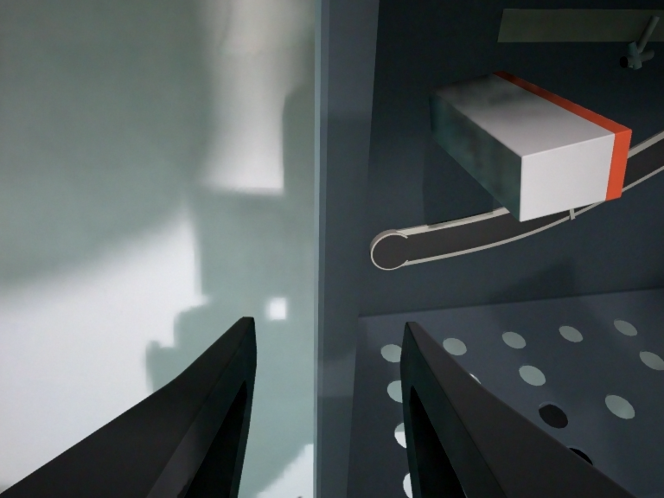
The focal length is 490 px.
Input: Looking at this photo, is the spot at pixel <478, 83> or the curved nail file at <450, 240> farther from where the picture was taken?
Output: the curved nail file at <450, 240>
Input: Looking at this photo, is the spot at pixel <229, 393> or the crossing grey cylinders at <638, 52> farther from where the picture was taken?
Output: the crossing grey cylinders at <638, 52>
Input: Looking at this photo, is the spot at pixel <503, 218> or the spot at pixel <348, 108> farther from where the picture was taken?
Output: the spot at pixel <503, 218>
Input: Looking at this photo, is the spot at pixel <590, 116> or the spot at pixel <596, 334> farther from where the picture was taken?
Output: the spot at pixel <596, 334>
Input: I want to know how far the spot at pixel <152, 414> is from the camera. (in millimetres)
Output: approx. 69mm
